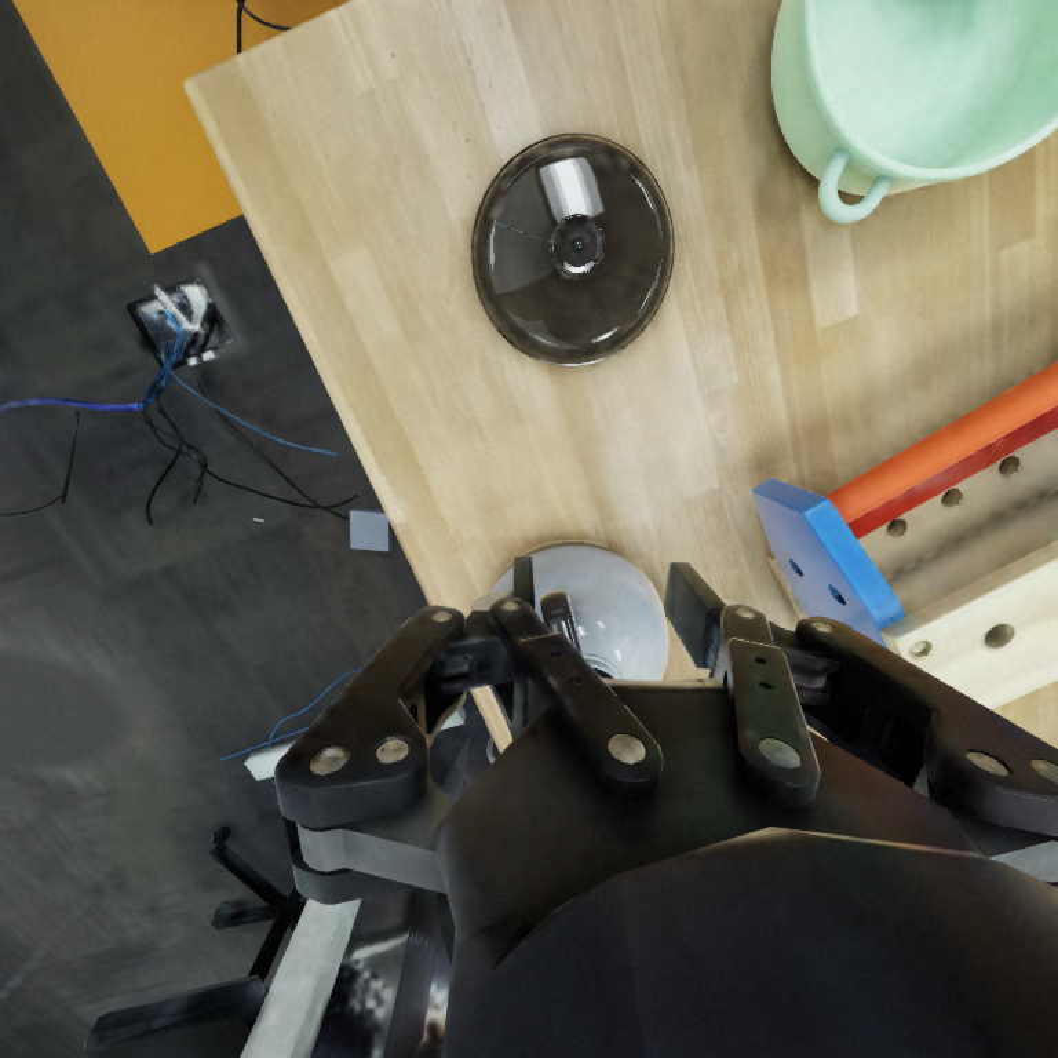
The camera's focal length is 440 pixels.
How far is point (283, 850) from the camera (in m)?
1.481
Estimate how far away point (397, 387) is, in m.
0.294
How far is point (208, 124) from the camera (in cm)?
24.9
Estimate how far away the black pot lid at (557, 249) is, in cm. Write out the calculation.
True span ~ 12.1 cm
Edges: (471, 249), (674, 249)
Span in the image = 674 - 471 = 203 px
Depth = focal length * true span / span in the image = 440 * 12.1 / 203 = 26.2 cm
